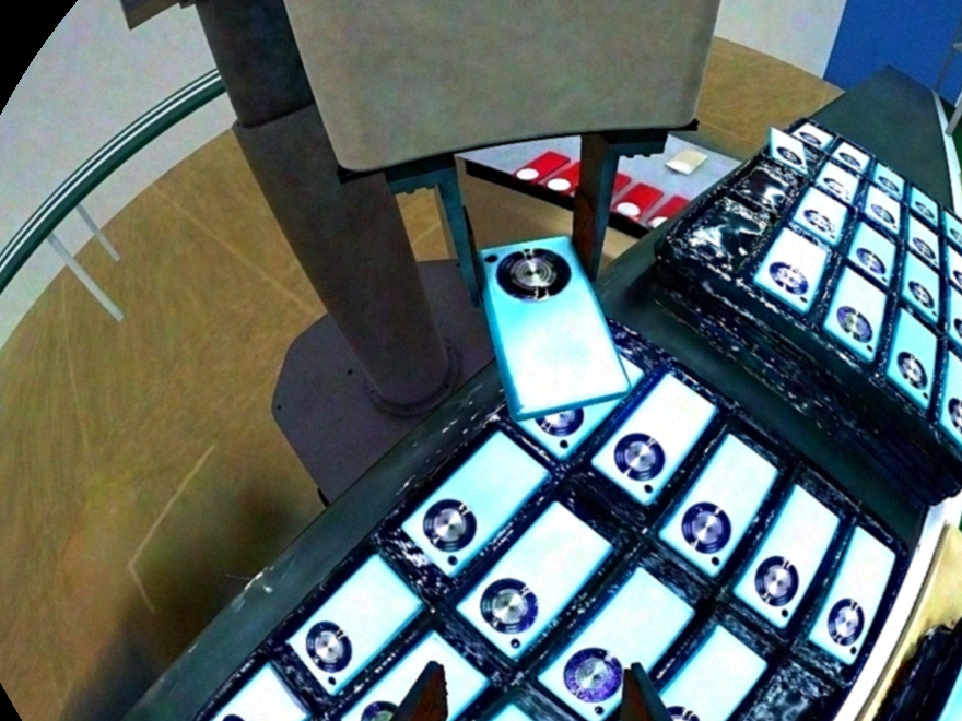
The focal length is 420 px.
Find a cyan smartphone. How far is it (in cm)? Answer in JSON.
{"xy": [560, 323], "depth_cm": 19.9}
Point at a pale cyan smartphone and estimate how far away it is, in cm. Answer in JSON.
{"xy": [585, 685], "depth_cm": 23.1}
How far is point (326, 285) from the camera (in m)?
0.49
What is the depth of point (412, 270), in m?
0.57
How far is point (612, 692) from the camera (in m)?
0.23
